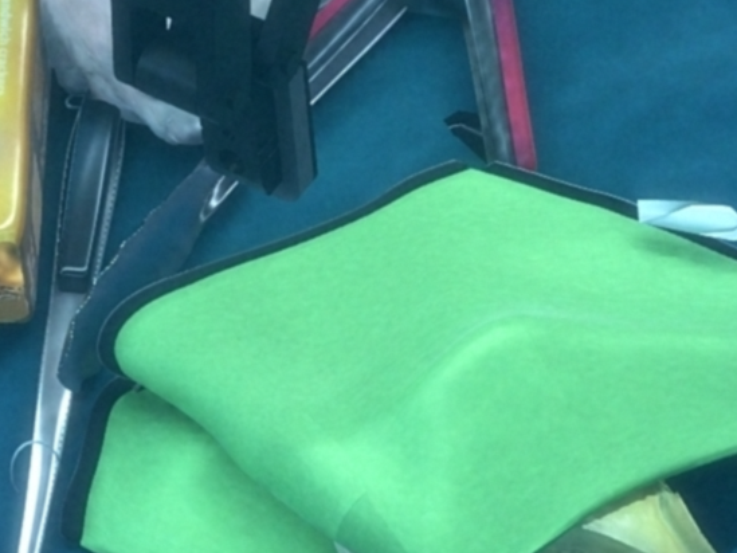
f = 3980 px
### What is the distance between the camera and point (646, 326)? (Unit: inches)
approx. 42.1 inches

### Does the gap between the lens and the lime green cloth @ (411, 371) exceed 20 inches?
yes

### Check whether the distance from the camera to the silver ladle @ (100, 157) exceeds 70 inches.
no

### the depth at point (571, 172)? (Unit: inches)
approx. 46.2 inches

### Give me the range from the camera to point (145, 408). (Unit: inches)
approx. 43.9 inches

### Say the depth of point (81, 533). (Unit: inches)
approx. 42.9 inches

